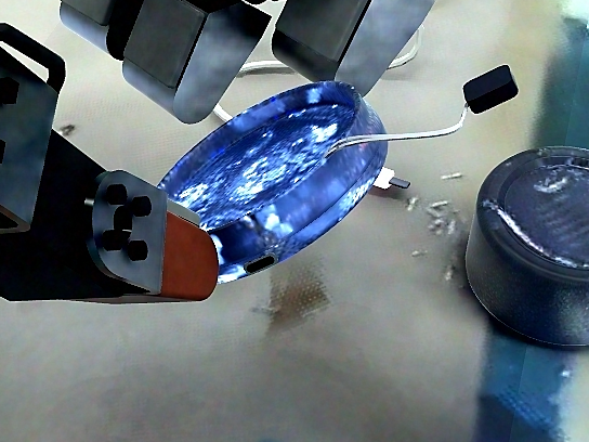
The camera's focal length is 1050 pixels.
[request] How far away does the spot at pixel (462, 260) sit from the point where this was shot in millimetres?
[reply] 388
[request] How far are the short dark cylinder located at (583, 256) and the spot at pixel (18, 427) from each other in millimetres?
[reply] 191
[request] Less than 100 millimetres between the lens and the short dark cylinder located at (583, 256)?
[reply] no
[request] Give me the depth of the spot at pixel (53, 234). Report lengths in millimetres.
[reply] 178
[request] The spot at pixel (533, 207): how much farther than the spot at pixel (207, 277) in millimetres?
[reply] 131
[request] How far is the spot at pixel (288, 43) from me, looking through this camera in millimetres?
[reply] 289
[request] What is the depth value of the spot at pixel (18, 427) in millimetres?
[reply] 340
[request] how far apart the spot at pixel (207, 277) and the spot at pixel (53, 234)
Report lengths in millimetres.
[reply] 58
